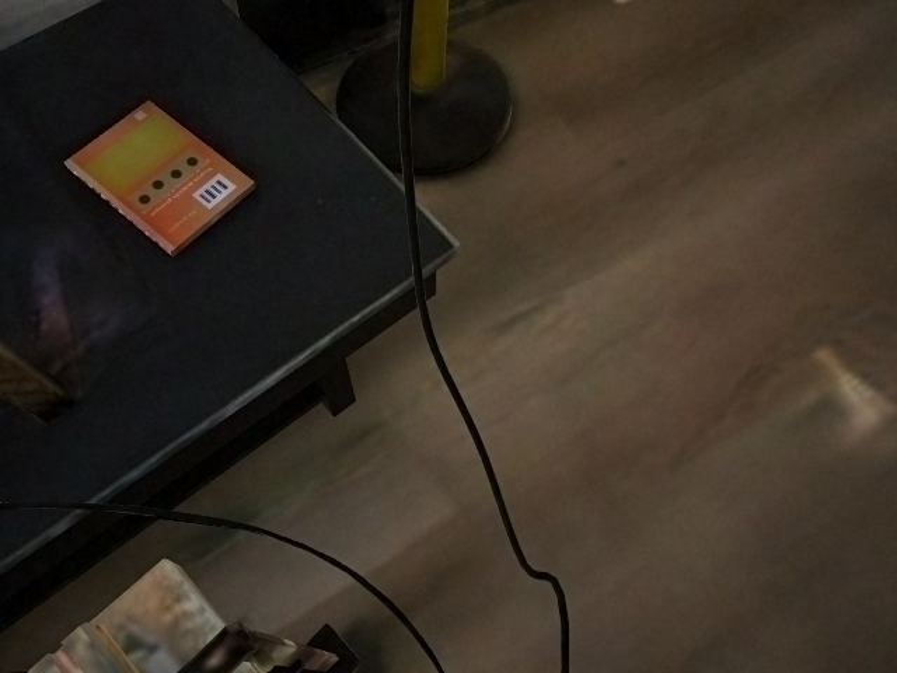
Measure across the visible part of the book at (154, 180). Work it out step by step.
True size ≈ 13.6 cm
Edges: (124, 216), (194, 134)
Size in the image = √((194 - 124)² + (216 - 134)²) = 108 px
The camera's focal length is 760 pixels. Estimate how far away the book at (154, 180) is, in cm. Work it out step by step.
Distance = focal length · true size / size in the image = 760 · 13.6 / 108 = 95.7 cm
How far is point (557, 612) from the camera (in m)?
1.102
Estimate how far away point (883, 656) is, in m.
1.088
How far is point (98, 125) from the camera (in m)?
0.952
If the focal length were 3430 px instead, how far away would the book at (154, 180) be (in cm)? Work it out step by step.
Distance = focal length · true size / size in the image = 3430 · 13.6 / 108 = 431.9 cm
